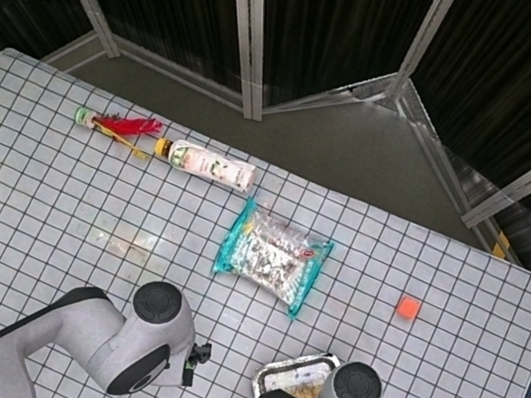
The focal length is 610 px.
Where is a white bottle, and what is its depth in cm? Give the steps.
Pixel: (200, 161)
Edge pixels: (162, 147), (253, 180)
Span in pixels = sqrt((253 - 162)^2 + (180 - 147)^2) = 97 px
Physical span ≈ 20.5 cm
Depth = focal length * physical span / span in pixels = 610 * 20.5 / 97 = 128.9 cm
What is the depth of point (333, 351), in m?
1.28
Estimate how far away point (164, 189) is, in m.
1.32
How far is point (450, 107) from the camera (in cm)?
179.7
